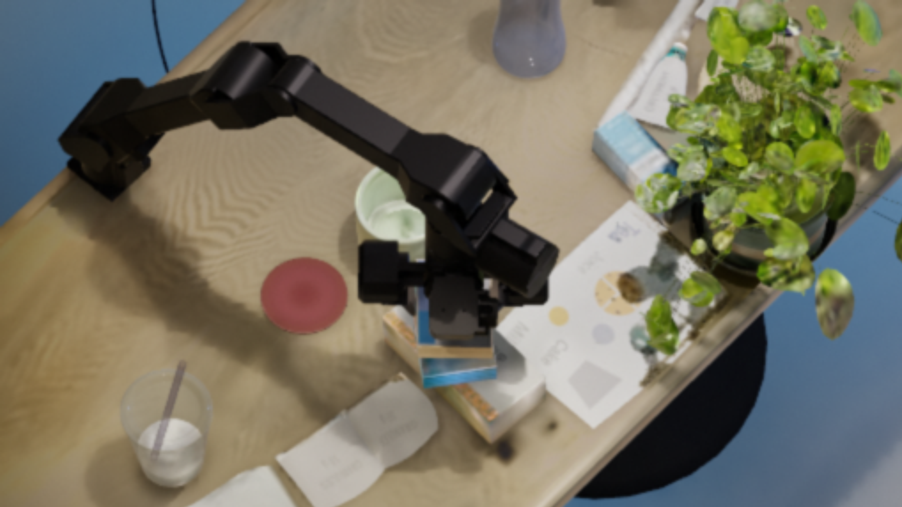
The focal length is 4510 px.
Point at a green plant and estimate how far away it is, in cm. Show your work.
Location: (768, 142)
Edge pixels: (704, 253), (821, 37)
Size in pixels = √((821 − 704)² + (253 − 37)²) = 246 px
True size ≈ 25.0 cm
Distance = focal length × true size ÷ size in pixels = 4510 × 25.0 ÷ 246 = 458.3 cm
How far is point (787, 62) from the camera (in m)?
4.710
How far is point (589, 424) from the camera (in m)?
4.559
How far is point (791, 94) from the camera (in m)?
4.596
